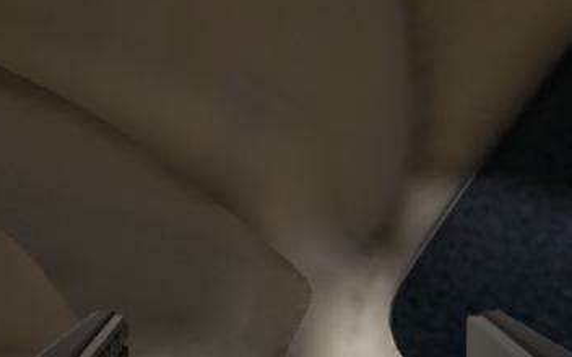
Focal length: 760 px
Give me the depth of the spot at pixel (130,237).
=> approximately 23.1 cm
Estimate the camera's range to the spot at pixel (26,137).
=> approximately 23.5 cm
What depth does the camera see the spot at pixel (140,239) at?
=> approximately 23.2 cm
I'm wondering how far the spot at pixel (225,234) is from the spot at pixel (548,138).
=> approximately 11.5 cm
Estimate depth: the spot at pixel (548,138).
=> approximately 26.2 cm
